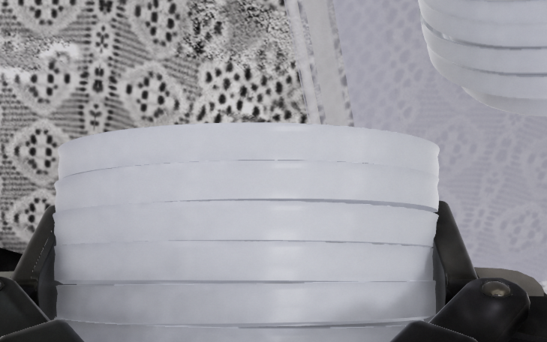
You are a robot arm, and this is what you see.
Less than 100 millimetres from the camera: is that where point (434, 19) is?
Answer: no
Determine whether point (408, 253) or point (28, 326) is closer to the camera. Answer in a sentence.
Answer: Point (28, 326) is the nearer one.
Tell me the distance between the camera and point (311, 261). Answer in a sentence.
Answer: Its depth is about 160 millimetres.
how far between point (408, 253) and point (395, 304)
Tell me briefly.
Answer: Close to 11 millimetres.
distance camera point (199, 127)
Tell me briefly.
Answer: Maybe 162 millimetres.
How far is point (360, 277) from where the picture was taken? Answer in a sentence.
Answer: The depth is 164 millimetres.
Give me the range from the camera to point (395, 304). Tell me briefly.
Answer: 168 millimetres from the camera.
